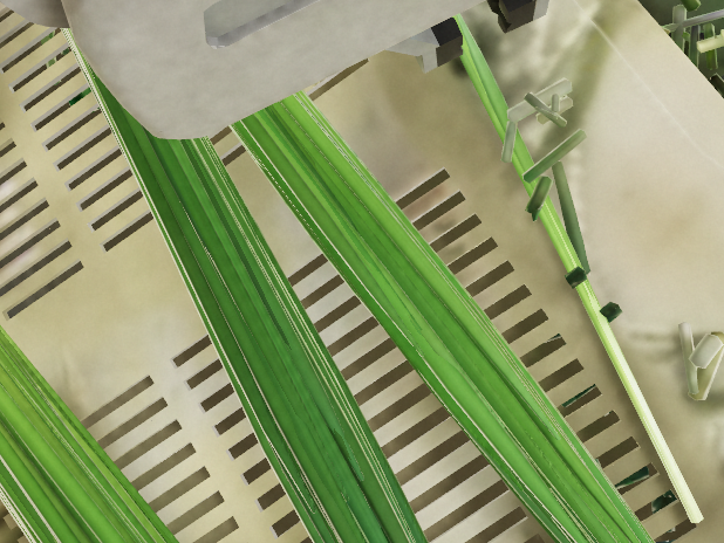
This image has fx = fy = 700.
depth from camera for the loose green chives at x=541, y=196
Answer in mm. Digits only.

257

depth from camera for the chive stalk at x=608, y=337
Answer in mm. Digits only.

249

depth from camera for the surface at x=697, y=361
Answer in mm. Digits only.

238

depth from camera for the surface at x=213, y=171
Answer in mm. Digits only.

261

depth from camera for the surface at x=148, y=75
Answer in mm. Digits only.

157

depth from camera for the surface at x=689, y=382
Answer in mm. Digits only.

243

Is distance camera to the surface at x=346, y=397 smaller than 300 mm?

yes

